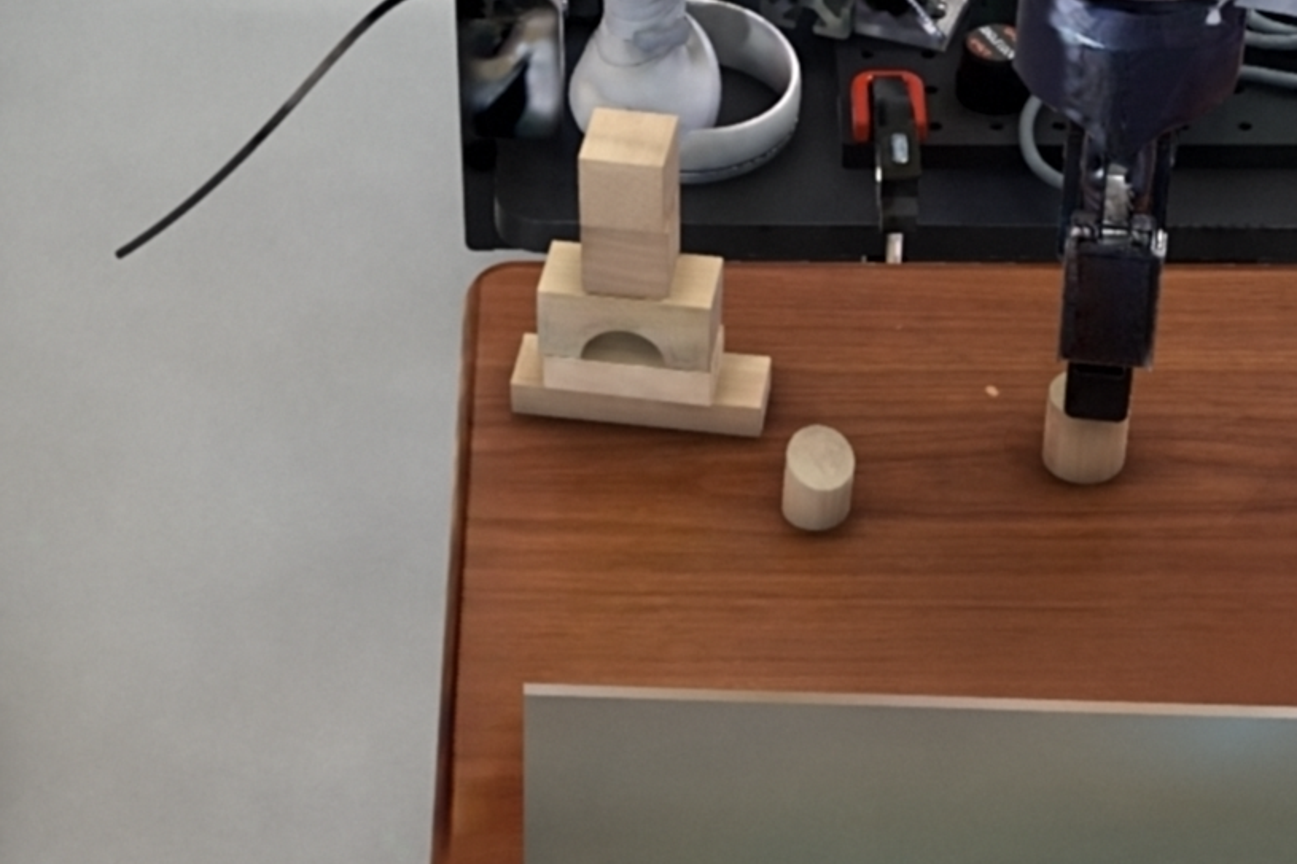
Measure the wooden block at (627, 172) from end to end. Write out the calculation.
True size ~ 4.1 cm
Opposite edges: (622, 228), (634, 111)
Apparent size = sqrt((634 - 622)**2 + (228 - 111)**2) = 118 px
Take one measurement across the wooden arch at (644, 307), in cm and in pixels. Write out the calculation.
True size ~ 6.5 cm
Opposite edges: (537, 296), (720, 315)
Apparent size = sqrt((720 - 537)**2 + (315 - 296)**2) = 184 px
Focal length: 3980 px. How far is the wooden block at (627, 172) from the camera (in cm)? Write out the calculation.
Distance = focal length * true size / apparent size = 3980 * 4.1 / 118 = 138.3 cm
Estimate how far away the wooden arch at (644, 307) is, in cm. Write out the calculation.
Distance = focal length * true size / apparent size = 3980 * 6.5 / 184 = 140.6 cm
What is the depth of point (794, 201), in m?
1.60
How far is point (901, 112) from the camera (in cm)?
157.5
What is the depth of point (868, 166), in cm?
162.1
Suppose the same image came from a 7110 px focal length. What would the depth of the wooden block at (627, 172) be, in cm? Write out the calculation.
Distance = focal length * true size / apparent size = 7110 * 4.1 / 118 = 247.0 cm
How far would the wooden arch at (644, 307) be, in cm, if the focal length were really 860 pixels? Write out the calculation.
Distance = focal length * true size / apparent size = 860 * 6.5 / 184 = 30.4 cm
